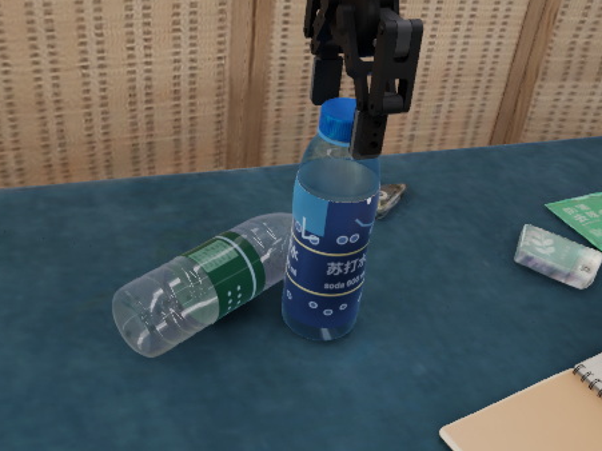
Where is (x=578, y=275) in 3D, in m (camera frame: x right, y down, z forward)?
(0.272, 0.049, 0.709)

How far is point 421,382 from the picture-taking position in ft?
1.95

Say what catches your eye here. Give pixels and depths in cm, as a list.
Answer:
- blue capped bottle [317,291]: 58.5 cm

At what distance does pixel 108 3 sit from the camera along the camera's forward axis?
96.5 centimetres

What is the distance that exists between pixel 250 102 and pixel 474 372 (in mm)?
614

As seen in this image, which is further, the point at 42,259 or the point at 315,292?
the point at 42,259

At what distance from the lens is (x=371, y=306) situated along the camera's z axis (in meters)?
0.67

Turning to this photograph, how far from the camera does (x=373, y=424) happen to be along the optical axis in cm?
55.4

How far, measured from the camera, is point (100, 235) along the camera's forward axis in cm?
71.5

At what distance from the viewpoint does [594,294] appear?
28.06 inches

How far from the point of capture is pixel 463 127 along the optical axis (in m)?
1.25

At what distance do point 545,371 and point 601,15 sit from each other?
0.78 m

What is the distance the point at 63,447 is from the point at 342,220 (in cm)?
26.5

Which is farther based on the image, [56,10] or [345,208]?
[56,10]

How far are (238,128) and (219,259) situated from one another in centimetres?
53.9

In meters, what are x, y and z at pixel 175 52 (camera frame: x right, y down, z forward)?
(-0.181, -0.249, 1.022)

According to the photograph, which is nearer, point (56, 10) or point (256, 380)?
point (256, 380)

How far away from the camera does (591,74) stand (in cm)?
124.6
